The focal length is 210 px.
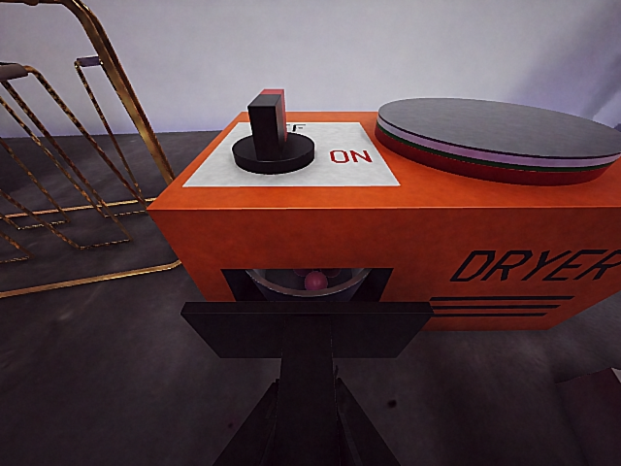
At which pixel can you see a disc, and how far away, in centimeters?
(571, 139), 8.9 centimeters

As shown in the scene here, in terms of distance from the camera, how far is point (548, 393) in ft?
0.391

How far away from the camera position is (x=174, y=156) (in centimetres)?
36.9

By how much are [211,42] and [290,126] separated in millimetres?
409

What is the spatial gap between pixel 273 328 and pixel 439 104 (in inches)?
6.77

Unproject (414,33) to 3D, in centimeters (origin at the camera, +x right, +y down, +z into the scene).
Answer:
(20.7, -39.5, 40.9)

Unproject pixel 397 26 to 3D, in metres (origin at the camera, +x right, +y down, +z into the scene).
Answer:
(0.168, -0.399, 0.399)

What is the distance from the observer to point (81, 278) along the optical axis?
178 mm

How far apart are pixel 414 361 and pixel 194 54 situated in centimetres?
57.4

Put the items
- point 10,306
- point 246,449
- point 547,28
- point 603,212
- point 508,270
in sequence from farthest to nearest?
point 547,28, point 10,306, point 508,270, point 603,212, point 246,449

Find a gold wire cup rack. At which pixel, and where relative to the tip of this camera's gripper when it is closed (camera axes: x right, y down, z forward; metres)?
(105, 55), offset (-0.125, -0.165, 0.055)

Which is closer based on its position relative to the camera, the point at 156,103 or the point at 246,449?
the point at 246,449

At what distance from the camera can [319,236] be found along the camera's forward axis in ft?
0.267

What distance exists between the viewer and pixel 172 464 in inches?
3.89

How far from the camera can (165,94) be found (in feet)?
1.408

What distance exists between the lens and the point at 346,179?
0.287ft

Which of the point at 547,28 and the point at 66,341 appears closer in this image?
the point at 66,341

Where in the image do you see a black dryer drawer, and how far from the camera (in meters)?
[280, 318], 0.075 meters

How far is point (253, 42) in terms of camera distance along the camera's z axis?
391mm

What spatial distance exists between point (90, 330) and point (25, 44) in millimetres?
568
